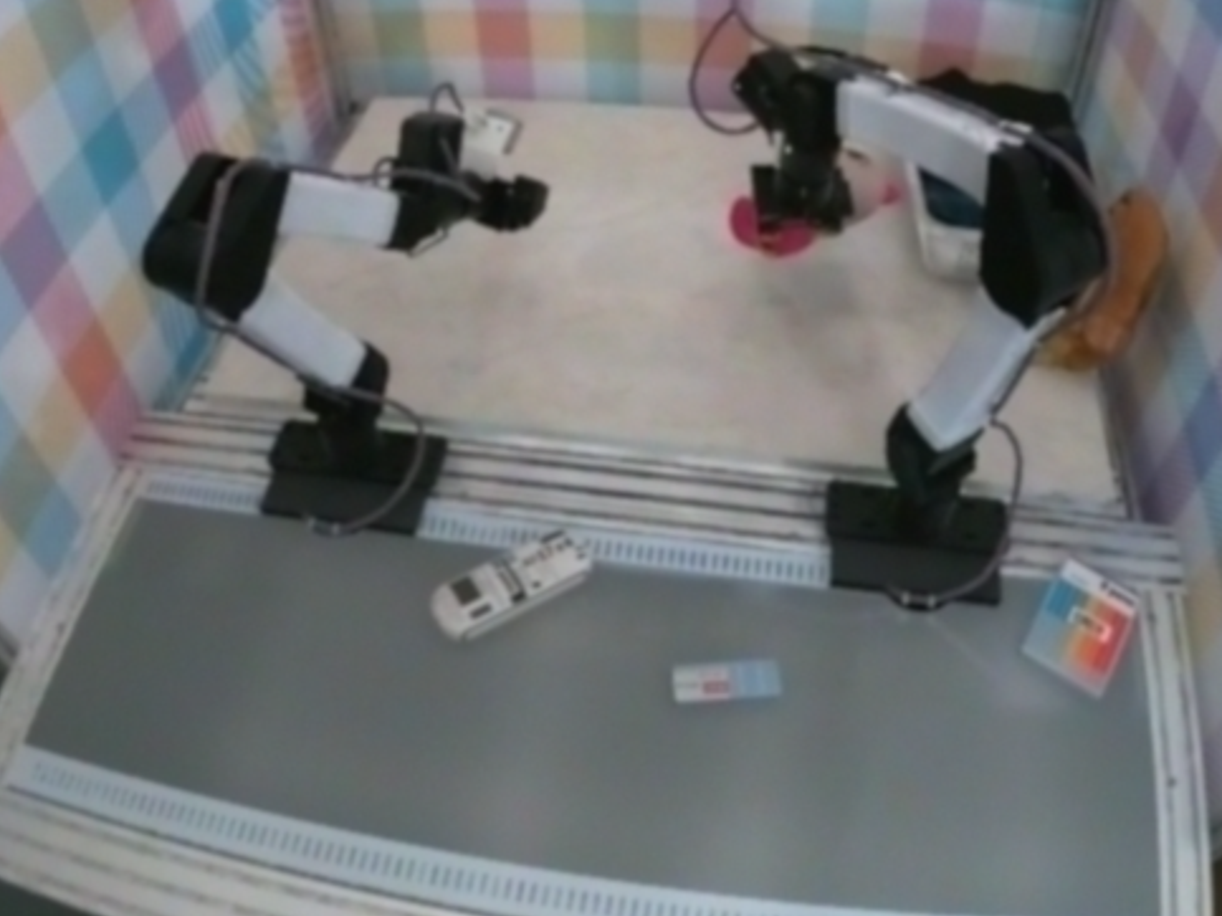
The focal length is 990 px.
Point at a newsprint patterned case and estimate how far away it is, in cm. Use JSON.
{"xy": [567, 557], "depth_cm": 96.2}
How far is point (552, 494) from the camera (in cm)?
105.1
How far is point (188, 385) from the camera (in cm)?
126.8
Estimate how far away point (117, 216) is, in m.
1.064
